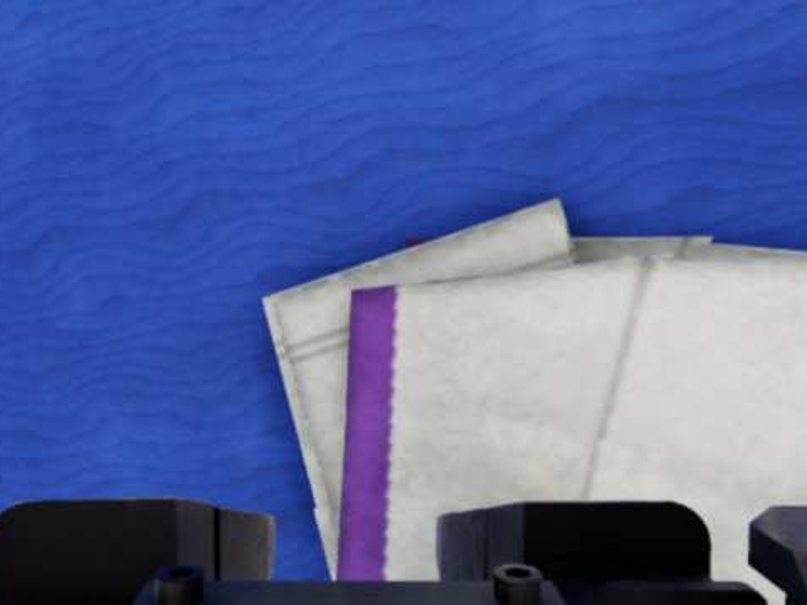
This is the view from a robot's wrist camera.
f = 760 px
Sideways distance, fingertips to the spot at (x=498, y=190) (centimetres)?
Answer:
right by 4.1
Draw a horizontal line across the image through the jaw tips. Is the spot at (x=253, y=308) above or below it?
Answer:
above
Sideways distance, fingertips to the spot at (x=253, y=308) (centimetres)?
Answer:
left by 3.5
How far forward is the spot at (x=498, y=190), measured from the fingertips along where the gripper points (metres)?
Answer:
0.039
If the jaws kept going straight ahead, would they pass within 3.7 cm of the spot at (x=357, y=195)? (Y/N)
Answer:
N
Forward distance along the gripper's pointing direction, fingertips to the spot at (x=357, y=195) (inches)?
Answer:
2.1
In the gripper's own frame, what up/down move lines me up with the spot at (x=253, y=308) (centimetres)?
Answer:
up by 5.1
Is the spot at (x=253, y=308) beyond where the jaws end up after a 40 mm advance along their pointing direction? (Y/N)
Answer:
Y
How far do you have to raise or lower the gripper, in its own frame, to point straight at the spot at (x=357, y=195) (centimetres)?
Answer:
up by 8.7
